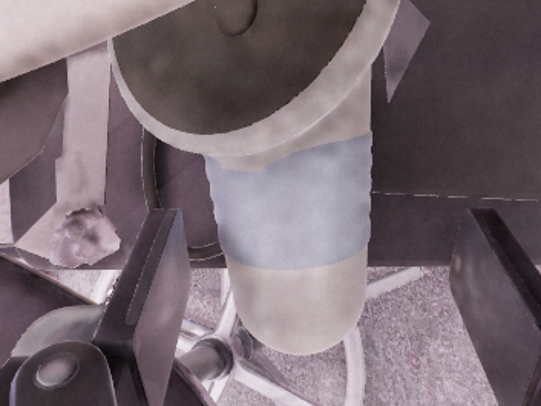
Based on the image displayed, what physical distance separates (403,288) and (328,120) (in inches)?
36.12

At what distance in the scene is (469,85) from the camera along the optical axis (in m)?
0.137

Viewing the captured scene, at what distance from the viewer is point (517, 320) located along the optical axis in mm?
77

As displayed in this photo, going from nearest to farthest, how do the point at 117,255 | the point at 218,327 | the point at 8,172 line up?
the point at 8,172
the point at 117,255
the point at 218,327

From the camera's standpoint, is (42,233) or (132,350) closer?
(132,350)

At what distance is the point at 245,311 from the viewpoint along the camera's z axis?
11.0cm

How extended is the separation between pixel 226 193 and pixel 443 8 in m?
0.090

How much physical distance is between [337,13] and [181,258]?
2.33 inches

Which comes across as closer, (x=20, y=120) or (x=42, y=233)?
(x=20, y=120)

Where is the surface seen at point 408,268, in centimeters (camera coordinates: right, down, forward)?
(24.0, 11.4, 84.4)

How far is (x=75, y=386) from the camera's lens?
62 millimetres

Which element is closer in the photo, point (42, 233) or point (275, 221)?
point (275, 221)

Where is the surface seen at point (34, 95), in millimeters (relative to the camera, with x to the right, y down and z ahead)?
(-17, -8, 36)

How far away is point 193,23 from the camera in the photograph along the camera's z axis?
0.088 metres

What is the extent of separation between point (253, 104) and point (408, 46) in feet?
0.277

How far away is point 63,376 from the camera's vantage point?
0.063m

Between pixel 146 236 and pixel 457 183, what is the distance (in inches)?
3.55

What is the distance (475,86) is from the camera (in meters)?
0.137

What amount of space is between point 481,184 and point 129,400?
0.107 meters

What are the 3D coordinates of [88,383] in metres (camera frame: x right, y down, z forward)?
(-0.023, 0.022, 0.062)

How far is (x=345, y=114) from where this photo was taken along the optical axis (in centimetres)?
9.2

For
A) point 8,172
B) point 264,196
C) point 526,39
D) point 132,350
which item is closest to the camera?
point 8,172

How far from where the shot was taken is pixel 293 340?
107 millimetres
